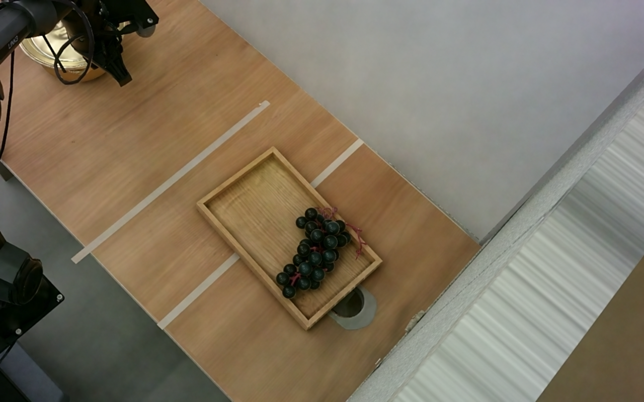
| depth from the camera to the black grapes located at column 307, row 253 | 0.966 m |
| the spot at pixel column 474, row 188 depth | 0.984 m |
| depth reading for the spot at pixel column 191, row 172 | 1.063 m |
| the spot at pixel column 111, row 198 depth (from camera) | 1.029 m |
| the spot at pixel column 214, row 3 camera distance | 1.166 m |
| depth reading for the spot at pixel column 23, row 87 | 1.088 m |
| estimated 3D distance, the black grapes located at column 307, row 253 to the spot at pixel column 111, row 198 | 0.323 m |
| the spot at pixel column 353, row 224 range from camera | 1.061 m |
